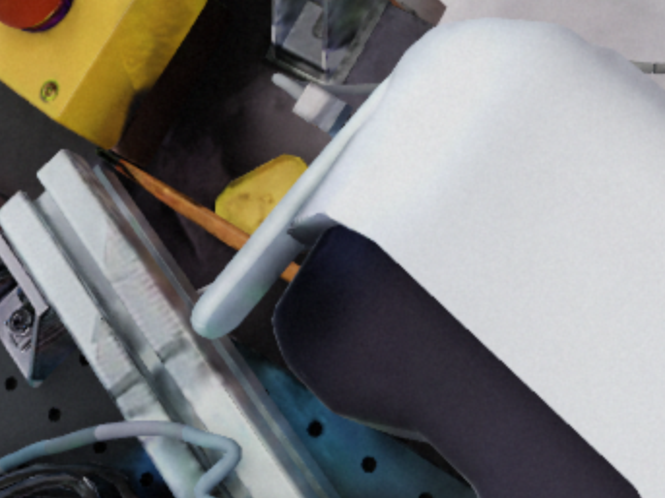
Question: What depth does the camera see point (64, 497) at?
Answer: Maybe 24.6 inches.

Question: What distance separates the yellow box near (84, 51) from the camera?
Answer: Depth: 25.3 inches.

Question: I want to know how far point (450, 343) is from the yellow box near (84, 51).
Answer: Somewhere around 8.1 inches.

